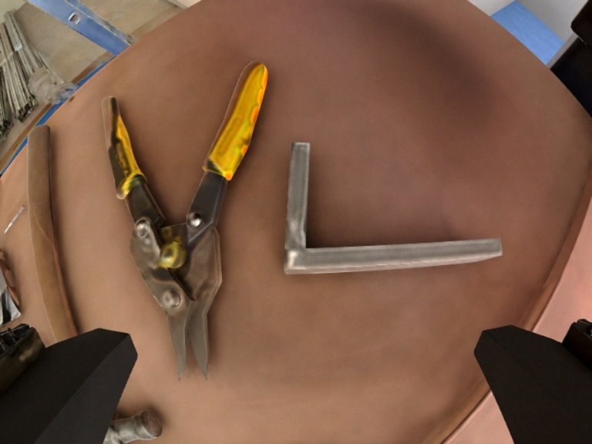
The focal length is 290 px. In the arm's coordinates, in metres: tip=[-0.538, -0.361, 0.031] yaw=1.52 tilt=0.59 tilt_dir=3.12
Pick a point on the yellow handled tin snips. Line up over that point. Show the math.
Yellow handled tin snips: pixel (161, 257)
Spot straight below the gripper: (303, 297)
Offset right in the picture ≈ -0.089 m
Offset up in the picture ≈ 0.021 m
Picture right, in the arm's axes = (cos(yaw), sin(yaw)) = (cos(1.52), sin(1.52)) = (0.051, 0.999)
Picture up, in the arm's axes = (-sin(yaw), cos(yaw)) = (-0.999, 0.051)
Move = offset right × picture right + offset up × picture up = -0.089 × (0.051, 0.999) + 0.021 × (-0.999, 0.051) = (-0.026, -0.088) m
New position = tip + move = (-0.538, -0.361) + (-0.026, -0.088) = (-0.564, -0.449) m
Length of the move = √((-0.026)² + (-0.088)²) = 0.092 m
Lined up already (within 0.02 m)? 0.092 ≥ 0.02, so no
